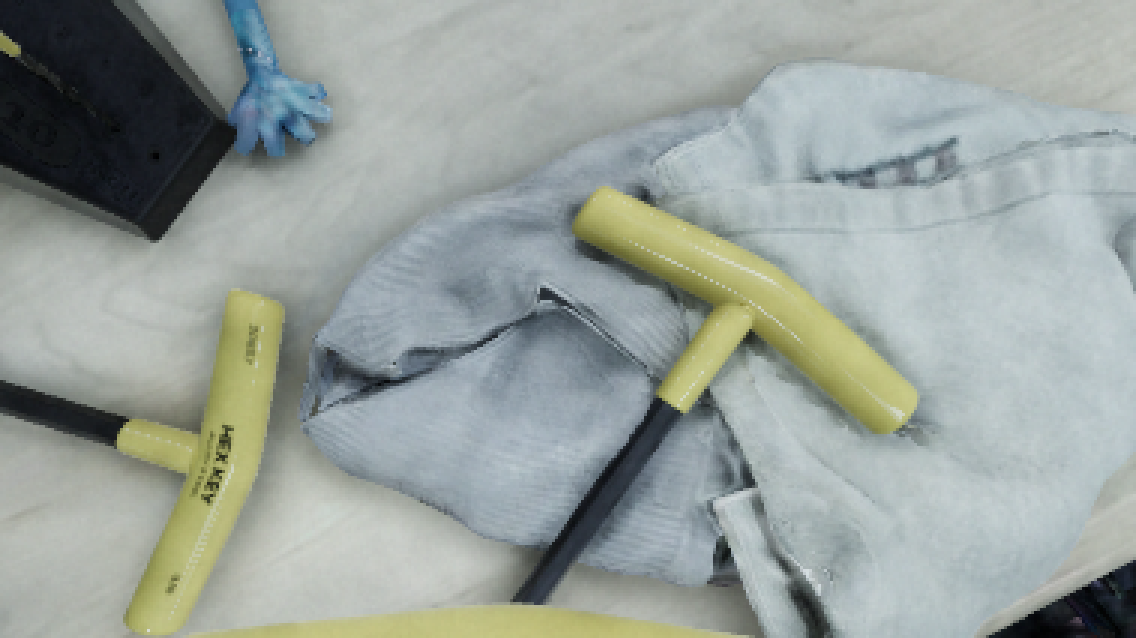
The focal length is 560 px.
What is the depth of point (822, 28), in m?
0.233
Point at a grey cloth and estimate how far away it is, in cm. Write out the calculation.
Pixel: (487, 316)
Endpoints: (422, 217), (669, 371)
Size in the image = √((669 - 422)² + (371 - 217)²) = 291 px
Physical size ≈ 10.4 cm
Depth = focal length · physical size / size in the image = 560 · 10.4 / 291 = 20.0 cm
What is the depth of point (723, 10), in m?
0.233
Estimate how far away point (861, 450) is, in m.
0.193
